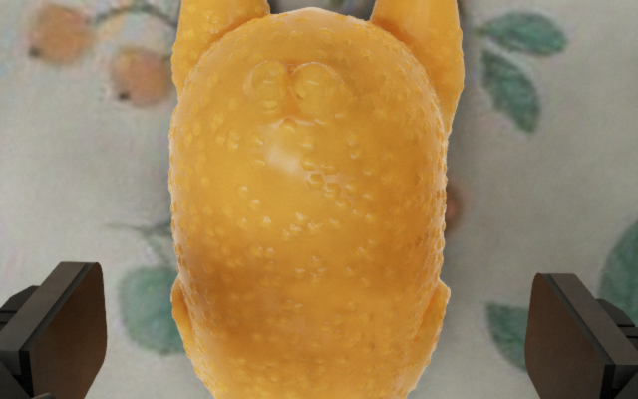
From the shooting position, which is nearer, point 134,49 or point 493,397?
point 134,49

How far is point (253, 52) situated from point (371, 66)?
23 millimetres

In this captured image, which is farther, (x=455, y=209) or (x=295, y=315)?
(x=455, y=209)

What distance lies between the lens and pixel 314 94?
5.14 inches

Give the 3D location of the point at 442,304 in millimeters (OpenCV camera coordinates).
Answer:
(29, 25, 175)

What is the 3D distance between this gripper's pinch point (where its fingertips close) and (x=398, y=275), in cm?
1.8

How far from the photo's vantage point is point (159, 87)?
19.7 centimetres

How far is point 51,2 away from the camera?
0.190m

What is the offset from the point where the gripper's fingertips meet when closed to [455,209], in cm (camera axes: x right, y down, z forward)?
(3.9, -1.8, 5.6)

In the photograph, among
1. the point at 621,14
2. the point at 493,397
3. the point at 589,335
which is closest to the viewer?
the point at 589,335

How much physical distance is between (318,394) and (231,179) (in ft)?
0.183

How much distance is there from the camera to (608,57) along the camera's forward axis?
0.640 ft

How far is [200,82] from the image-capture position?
149 millimetres

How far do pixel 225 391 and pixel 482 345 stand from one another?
8.6cm

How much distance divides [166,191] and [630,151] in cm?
12.9

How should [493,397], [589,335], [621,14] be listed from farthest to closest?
[493,397]
[621,14]
[589,335]

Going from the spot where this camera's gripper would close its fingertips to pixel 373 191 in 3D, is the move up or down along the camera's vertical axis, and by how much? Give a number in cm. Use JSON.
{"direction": "up", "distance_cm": 2.2}

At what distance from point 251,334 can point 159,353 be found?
7.7cm

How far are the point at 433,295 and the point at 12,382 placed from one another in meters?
0.102

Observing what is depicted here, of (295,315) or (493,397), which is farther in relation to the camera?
(493,397)

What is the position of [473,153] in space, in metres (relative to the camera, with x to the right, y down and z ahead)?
(0.043, -0.013, 0.203)

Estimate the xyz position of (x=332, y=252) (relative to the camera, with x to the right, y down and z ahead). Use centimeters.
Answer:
(0.3, 1.0, 14.4)

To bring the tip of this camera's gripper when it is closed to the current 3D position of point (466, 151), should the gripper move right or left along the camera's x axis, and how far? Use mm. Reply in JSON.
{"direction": "right", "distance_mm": 41}

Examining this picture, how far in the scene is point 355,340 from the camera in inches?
6.16

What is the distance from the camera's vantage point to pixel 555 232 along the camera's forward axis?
0.209 meters

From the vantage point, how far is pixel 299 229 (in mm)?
141

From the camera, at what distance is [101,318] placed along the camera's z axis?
0.475ft
